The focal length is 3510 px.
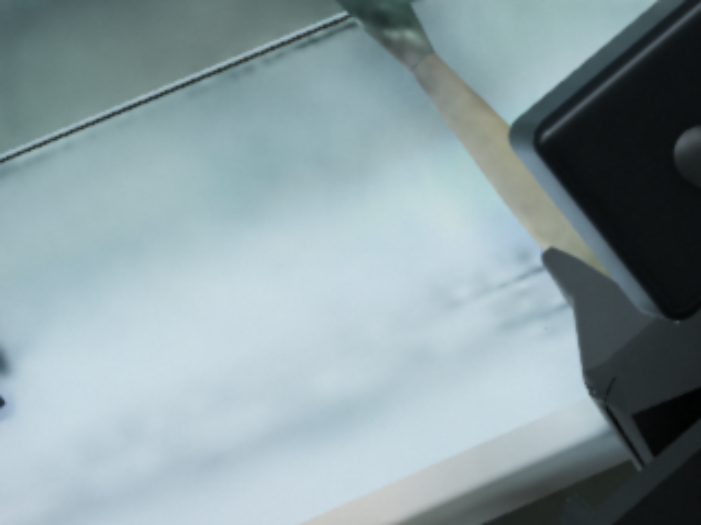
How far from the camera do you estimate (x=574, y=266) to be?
27.36 inches

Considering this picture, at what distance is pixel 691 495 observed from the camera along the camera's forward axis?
62.2 cm

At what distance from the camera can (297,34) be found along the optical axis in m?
0.764

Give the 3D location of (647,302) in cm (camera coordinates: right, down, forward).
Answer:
(4.9, 0.7, 58.4)

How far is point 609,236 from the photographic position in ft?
1.891

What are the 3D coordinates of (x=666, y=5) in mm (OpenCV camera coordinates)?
(53, -43, 585)

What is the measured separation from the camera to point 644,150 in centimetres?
57.5

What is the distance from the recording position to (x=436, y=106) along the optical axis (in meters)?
0.731

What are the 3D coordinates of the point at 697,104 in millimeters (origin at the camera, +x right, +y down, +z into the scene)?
(57, -26, 576)

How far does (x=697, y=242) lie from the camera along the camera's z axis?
578 millimetres

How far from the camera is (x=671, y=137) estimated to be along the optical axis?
57.6 cm

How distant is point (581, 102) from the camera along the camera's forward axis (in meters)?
0.573
